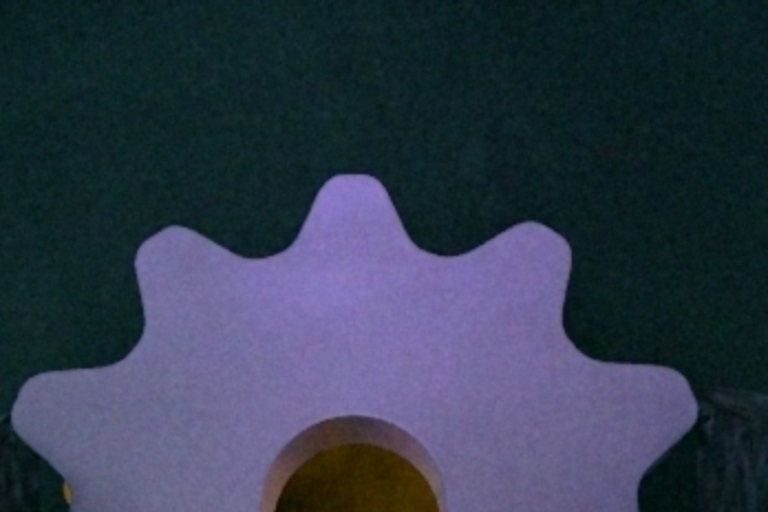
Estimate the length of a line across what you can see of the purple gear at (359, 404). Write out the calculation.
Physical span ~ 5.2 cm
Edge pixels: (13, 404), (696, 404)
Span in the image = 696 - 13 = 683 px
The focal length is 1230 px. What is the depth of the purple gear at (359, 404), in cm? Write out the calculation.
Distance = focal length * physical span / span in the image = 1230 * 5.2 / 683 = 9.4 cm
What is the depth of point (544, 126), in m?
0.155
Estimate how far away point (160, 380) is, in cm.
9.4
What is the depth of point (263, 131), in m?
0.155
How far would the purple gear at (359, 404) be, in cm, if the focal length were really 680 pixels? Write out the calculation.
Distance = focal length * physical span / span in the image = 680 * 5.2 / 683 = 5.2 cm
